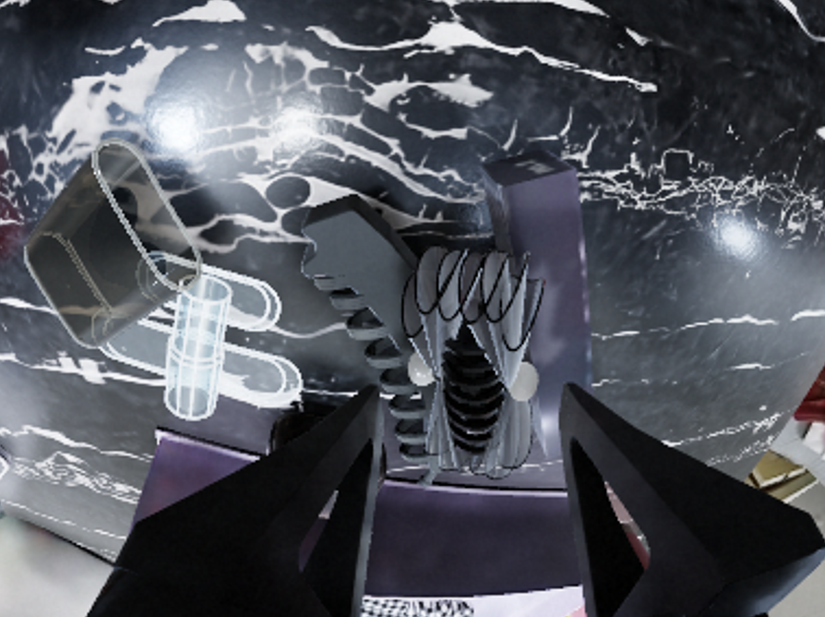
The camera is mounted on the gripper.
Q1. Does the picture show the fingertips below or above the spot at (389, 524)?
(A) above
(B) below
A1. A

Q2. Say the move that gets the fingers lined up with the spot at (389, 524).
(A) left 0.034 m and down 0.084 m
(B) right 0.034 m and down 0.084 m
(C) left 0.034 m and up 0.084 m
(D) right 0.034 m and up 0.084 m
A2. A

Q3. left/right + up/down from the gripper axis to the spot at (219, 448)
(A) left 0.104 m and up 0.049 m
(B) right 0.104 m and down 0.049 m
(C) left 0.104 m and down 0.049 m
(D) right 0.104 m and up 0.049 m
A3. C

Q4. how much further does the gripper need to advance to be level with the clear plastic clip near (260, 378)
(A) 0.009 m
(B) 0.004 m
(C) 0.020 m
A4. C

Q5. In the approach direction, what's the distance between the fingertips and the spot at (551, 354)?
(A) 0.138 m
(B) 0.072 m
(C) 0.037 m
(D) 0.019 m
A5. D

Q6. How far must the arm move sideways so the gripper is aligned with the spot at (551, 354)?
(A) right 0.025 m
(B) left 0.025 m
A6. A

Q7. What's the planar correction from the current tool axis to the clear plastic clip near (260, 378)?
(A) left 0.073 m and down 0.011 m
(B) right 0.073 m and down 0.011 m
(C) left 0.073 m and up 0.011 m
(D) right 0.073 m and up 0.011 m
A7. A

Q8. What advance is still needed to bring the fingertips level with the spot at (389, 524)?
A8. 0.013 m

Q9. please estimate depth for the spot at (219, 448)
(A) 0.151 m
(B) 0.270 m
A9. A

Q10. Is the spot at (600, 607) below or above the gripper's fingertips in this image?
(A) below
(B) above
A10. A

